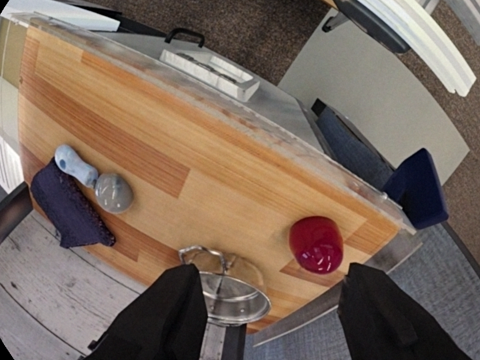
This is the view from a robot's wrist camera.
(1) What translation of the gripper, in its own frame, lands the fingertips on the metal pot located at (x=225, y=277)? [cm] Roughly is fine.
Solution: left by 5 centimeters; down by 8 centimeters; forward by 11 centimeters
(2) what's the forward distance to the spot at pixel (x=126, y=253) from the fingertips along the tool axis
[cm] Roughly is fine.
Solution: 11 centimeters
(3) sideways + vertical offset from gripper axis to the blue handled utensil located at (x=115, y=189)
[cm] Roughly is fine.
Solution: left by 12 centimeters; up by 2 centimeters
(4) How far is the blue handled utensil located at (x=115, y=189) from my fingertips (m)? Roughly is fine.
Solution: 0.14 meters
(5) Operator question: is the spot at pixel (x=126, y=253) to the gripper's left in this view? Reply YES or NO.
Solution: YES
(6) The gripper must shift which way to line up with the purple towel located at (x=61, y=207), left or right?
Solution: left
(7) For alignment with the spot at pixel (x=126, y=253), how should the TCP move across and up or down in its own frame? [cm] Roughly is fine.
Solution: left by 16 centimeters; down by 6 centimeters
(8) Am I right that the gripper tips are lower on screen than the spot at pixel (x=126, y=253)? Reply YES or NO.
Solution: YES
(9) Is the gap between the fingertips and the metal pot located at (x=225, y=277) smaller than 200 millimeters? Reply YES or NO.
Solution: YES
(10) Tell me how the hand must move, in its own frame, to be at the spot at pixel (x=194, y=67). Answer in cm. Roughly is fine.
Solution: left by 8 centimeters; up by 13 centimeters; forward by 15 centimeters
